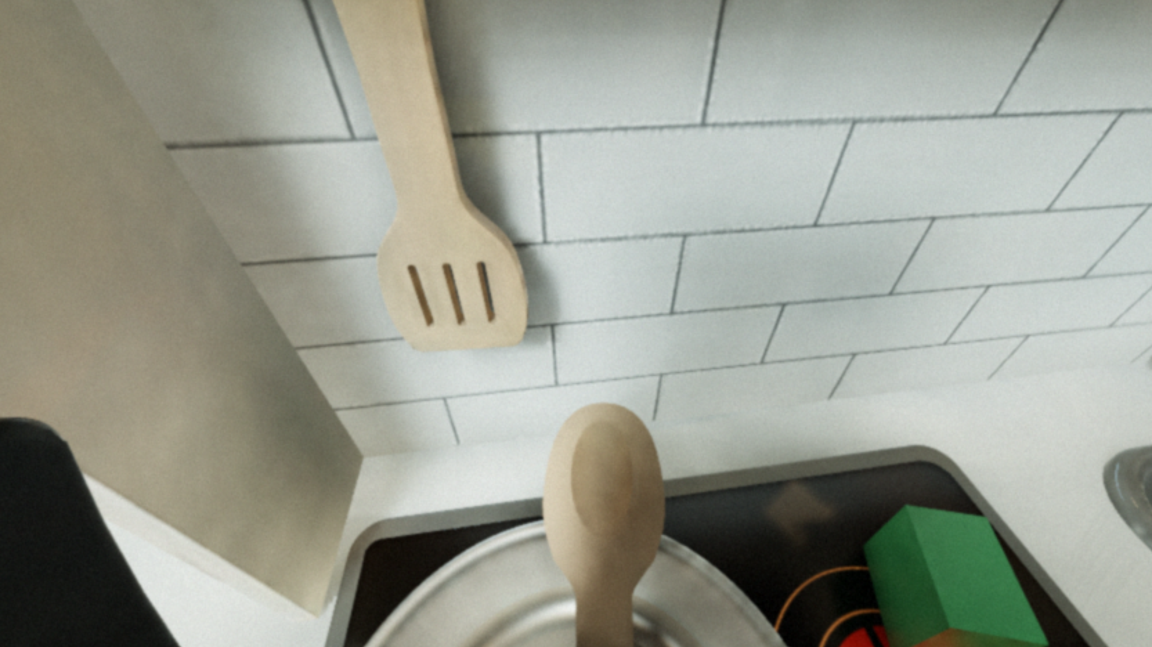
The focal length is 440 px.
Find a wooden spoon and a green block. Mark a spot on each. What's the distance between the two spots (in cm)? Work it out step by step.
Wooden spoon: pixel (610, 440), depth: about 13.8 cm
Green block: pixel (931, 571), depth: about 14.0 cm
Offset in the image plane: about 11.1 cm
Depth offset = 14.0 - 13.8 = 0.2 cm
Straight-line distance = sqrt(offset in the image plane^2 + depth offset^2) = sqrt(11.1^2 + 0.2^2) = 11.1 cm
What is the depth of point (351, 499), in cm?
19.8
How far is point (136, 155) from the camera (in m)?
0.106
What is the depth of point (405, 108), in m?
0.097
